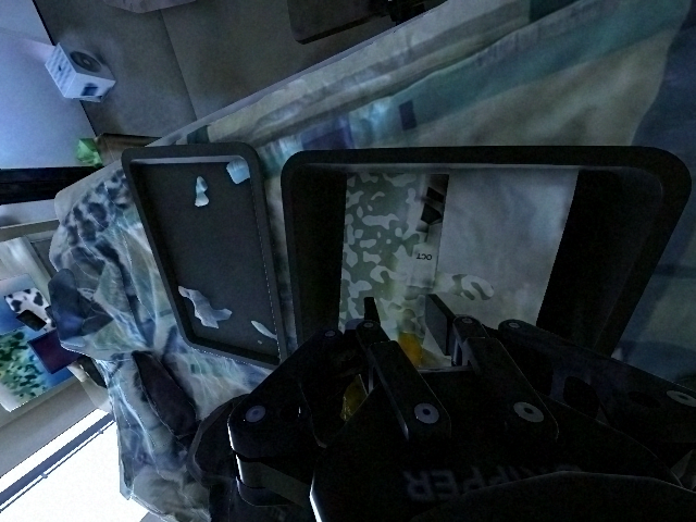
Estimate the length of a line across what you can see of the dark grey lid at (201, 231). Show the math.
True span ≈ 37.0 cm
Edge pixels: (188, 144), (220, 355)
Span in the image = sqrt((220 - 188)^2 + (355 - 144)^2) = 213 px
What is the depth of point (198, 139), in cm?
34.6
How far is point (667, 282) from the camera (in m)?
0.219
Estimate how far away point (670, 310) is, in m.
0.226
